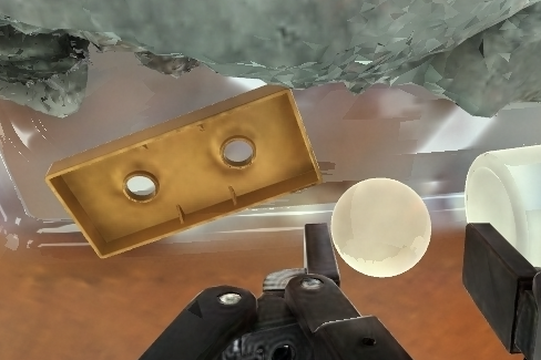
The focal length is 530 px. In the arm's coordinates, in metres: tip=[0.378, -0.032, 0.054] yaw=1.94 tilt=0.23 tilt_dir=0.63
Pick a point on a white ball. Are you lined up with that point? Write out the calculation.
White ball: pixel (368, 233)
Where the gripper would land: (387, 240)
Offset right in the picture ≈ -0.006 m
Offset up in the picture ≈ 0.002 m
Picture right, in the arm's axes = (cos(yaw), sin(yaw)) = (cos(1.94), sin(1.94)) = (-0.361, 0.933)
Picture up, in the arm's axes = (-sin(yaw), cos(yaw)) = (-0.933, -0.361)
Move = offset right × picture right + offset up × picture up = -0.006 × (-0.361, 0.933) + 0.002 × (-0.933, -0.361) = (0.000, -0.006) m
Target = tip + move = (0.378, -0.032) + (0.000, -0.006) = (0.378, -0.038) m
Length of the move = √(0.000² + (-0.006)²) = 0.006 m
Lined up (within 0.02 m)? 0.006 < 0.02, so yes
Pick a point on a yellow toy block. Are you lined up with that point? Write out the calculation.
Yellow toy block: pixel (258, 117)
Where the gripper would land: (387, 240)
Offset right in the picture ≈ -0.040 m
Offset up in the picture ≈ 0.033 m
Picture right, in the arm's axes = (cos(yaw), sin(yaw)) = (cos(1.94), sin(1.94)) = (-0.361, 0.933)
Picture up, in the arm's axes = (-sin(yaw), cos(yaw)) = (-0.933, -0.361)
Move = offset right × picture right + offset up × picture up = -0.040 × (-0.361, 0.933) + 0.033 × (-0.933, -0.361) = (-0.016, -0.049) m
Target = tip + move = (0.378, -0.032) + (-0.016, -0.049) = (0.362, -0.081) m
Length of the move = √((-0.016)² + (-0.049)²) = 0.052 m
Lined up (within 0.02 m)? 0.052 ≥ 0.02, so no
